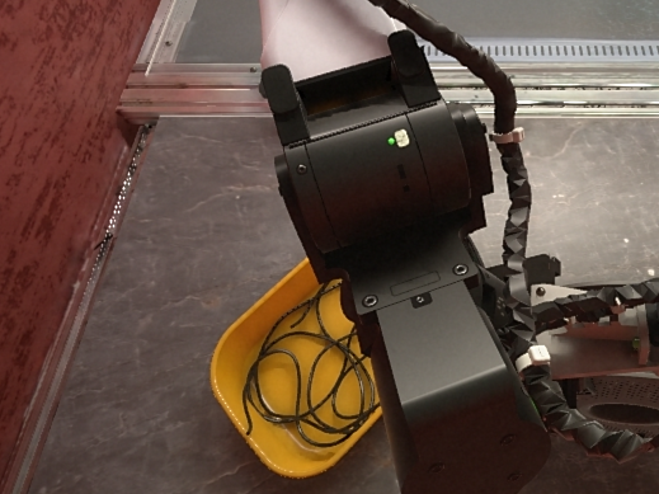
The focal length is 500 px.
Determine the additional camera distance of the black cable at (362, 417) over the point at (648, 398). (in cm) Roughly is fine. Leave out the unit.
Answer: 16
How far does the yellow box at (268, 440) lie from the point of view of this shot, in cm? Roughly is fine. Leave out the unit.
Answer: 51
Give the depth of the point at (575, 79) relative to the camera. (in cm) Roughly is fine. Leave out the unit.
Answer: 61
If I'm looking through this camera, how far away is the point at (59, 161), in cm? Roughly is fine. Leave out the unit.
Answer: 68
